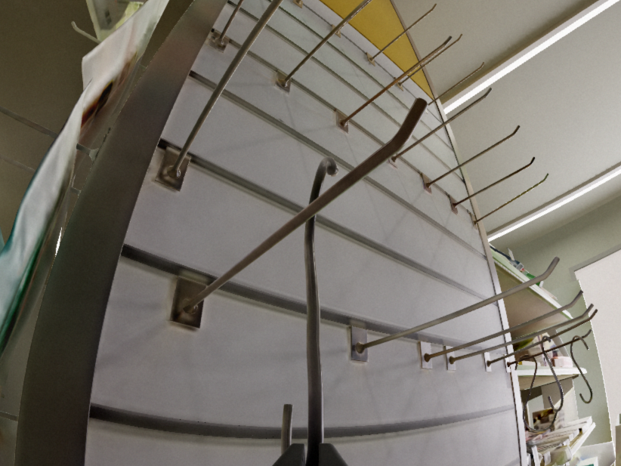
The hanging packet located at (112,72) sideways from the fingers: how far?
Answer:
Left 184 mm.
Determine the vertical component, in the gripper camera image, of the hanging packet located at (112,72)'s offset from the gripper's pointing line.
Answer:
Up 179 mm.
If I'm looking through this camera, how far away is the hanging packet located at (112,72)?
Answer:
258 mm.
